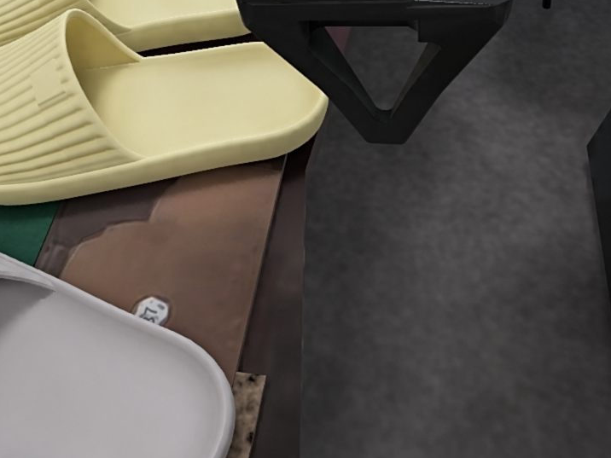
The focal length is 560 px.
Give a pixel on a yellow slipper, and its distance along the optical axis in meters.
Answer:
[129, 122], 0.353 meters

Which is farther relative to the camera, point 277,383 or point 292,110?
point 292,110

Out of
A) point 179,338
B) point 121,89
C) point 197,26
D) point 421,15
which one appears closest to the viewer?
point 421,15

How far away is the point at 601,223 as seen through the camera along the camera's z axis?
0.886 m

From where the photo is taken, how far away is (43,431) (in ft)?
0.855

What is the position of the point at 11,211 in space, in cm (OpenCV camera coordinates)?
(-17.9, -1.0, 34.0)

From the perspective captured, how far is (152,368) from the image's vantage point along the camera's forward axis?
0.906 feet

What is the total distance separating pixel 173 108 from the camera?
0.359 meters

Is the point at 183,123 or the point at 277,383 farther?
the point at 183,123

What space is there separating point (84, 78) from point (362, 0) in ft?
0.950

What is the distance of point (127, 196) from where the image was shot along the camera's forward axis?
1.134 ft

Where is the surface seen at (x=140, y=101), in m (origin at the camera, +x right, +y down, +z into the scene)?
(-0.107, -0.082, 0.360)

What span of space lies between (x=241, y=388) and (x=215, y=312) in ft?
0.144

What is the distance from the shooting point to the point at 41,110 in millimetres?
309

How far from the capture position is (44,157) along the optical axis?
0.317 metres

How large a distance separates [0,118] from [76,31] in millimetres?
74

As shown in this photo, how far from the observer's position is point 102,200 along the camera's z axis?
0.345m

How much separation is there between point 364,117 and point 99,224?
20.8cm
